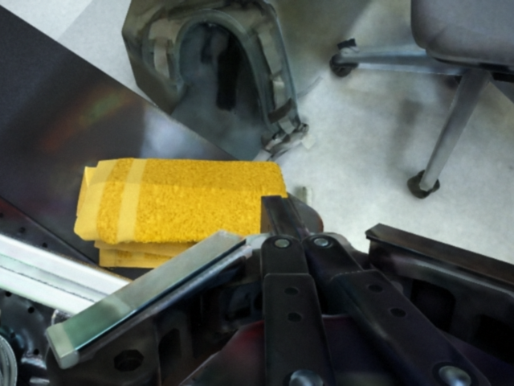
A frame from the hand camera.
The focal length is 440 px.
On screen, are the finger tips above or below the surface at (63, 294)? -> above
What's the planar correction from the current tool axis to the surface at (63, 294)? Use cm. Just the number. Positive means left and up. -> (+13.8, -13.3)
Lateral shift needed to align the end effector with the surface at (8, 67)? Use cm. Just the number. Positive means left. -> +22.1
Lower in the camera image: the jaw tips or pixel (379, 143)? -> the jaw tips
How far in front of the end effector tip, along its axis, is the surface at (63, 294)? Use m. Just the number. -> 0.137
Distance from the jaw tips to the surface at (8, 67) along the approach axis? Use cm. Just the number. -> 31.2
